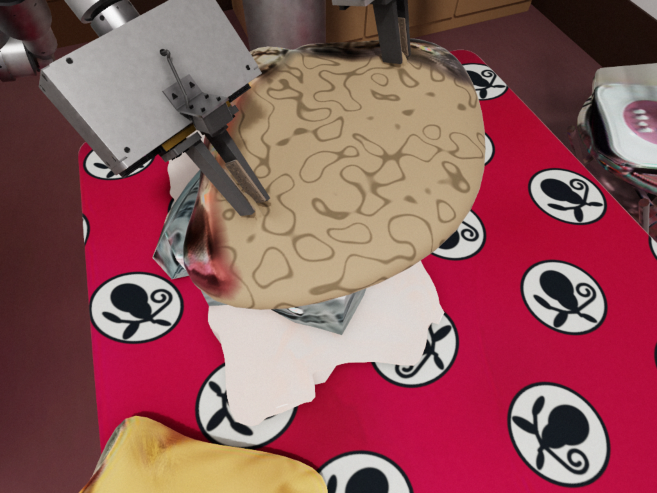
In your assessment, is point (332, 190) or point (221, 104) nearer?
point (221, 104)

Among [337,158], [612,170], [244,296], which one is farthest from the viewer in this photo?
[612,170]

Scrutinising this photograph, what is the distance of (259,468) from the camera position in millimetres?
471

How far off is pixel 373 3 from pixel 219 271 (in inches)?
12.86

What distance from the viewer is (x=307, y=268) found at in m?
0.416

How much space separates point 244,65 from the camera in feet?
1.278

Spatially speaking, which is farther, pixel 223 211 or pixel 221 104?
pixel 223 211

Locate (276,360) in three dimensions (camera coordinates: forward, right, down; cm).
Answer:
(55.6, -6.4, 14.1)

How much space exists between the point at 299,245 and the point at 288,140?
13.8 centimetres

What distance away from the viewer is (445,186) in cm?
46.5

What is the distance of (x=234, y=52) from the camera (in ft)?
1.260

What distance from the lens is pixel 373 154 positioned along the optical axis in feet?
1.597

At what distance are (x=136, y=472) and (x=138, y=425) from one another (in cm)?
4.8

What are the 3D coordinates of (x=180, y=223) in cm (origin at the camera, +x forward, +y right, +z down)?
(59.0, -19.4, -3.0)

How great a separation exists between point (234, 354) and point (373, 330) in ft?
0.593

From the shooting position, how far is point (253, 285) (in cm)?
40.8

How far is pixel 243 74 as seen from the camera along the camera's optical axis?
0.389 meters

